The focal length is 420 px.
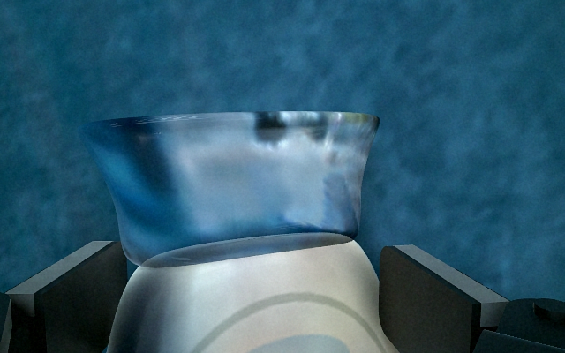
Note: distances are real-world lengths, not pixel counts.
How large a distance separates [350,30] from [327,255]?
8.0 centimetres

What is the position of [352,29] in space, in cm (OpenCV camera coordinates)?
(2.4, -4.9, 14.1)

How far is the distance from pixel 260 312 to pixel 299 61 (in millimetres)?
85

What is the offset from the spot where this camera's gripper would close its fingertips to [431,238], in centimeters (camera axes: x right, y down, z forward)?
(5.6, -0.6, 3.0)

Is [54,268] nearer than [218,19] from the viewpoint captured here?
Yes

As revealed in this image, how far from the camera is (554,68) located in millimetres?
140

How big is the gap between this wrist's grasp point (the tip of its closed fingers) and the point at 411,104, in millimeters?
78

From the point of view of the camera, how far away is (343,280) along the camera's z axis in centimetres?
10.0

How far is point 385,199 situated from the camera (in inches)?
5.44

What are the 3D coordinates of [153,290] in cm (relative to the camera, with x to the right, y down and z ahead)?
(-2.8, 2.5, 9.1)

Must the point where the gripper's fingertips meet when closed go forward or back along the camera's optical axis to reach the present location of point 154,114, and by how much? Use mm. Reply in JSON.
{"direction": "forward", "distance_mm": 31}

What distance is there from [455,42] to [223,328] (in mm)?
117

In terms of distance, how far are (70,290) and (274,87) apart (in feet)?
0.288

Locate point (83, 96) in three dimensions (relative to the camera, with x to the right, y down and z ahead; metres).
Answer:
(-0.066, -0.027, 0.140)

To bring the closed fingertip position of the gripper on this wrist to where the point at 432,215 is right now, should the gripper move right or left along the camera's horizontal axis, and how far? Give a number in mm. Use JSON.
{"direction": "right", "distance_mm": 56}

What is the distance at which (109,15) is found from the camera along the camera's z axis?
14.1 cm

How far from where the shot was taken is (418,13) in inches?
5.54

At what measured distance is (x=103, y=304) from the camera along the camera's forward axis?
9.4 centimetres

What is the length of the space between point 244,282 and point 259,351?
0.048 ft

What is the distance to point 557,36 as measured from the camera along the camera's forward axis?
14.1 cm

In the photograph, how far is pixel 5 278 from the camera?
0.137 m

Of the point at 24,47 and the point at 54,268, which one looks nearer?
the point at 54,268

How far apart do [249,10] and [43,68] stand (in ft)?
0.235

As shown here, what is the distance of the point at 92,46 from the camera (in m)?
0.140
